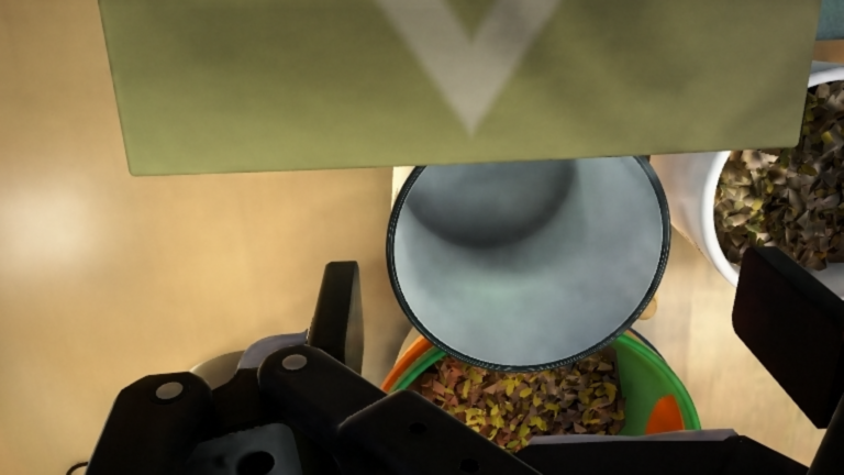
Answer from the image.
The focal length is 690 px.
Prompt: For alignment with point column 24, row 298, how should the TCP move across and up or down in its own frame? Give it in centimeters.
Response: Shift 19 centimeters left and 6 centimeters down.

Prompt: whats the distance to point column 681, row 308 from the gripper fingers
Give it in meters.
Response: Estimated at 0.15 meters.

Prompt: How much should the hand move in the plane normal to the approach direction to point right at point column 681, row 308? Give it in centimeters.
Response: Go 8 centimeters right and 7 centimeters down.

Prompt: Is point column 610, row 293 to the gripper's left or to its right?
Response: Confirmed: right.

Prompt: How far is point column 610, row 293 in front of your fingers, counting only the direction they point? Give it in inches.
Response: Approximately 1 inch.

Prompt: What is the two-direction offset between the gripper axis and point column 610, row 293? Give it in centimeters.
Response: Move 3 centimeters right and 2 centimeters down.

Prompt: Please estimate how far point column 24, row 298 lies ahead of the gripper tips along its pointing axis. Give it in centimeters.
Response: About 10 centimeters along the axis.

